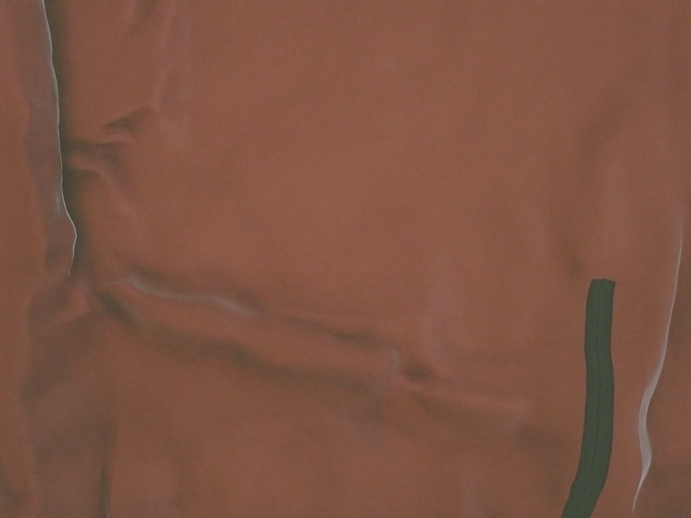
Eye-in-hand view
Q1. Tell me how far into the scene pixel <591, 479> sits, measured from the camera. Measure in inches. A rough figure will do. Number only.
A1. 9

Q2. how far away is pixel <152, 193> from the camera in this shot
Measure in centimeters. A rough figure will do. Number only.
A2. 24

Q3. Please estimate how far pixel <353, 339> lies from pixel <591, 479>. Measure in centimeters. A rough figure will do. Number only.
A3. 10

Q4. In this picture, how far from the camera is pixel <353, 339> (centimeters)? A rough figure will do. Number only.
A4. 22

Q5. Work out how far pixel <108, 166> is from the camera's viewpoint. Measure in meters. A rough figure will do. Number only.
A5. 0.23

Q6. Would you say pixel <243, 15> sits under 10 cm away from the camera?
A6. no

